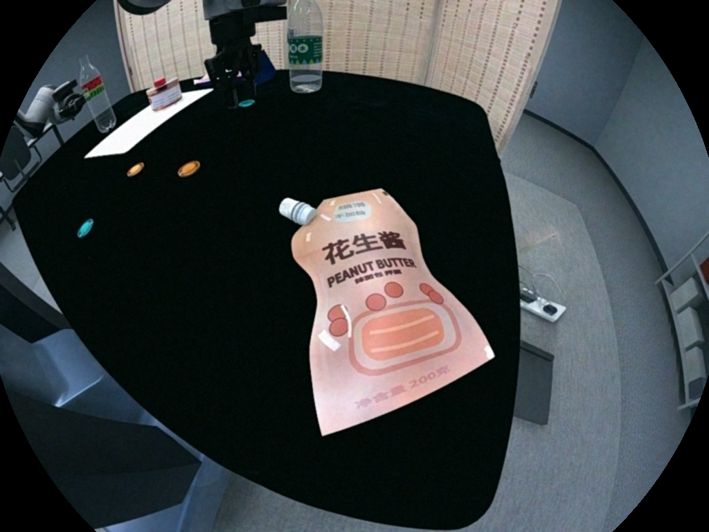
Input: the depth at the white board at pixel (138, 129), in centimeters? Roughly is fine. Write numbers in words.
Output: Thirty-four centimetres.
Input: How do the pink sauce pouch at pixel (388, 287) and the spot at pixel (196, 43) compare, which is closer to the camera?
Output: The pink sauce pouch at pixel (388, 287).
Input: closer one? the power strip at pixel (541, 309) / the round tub at pixel (173, 96)
Output: The round tub.
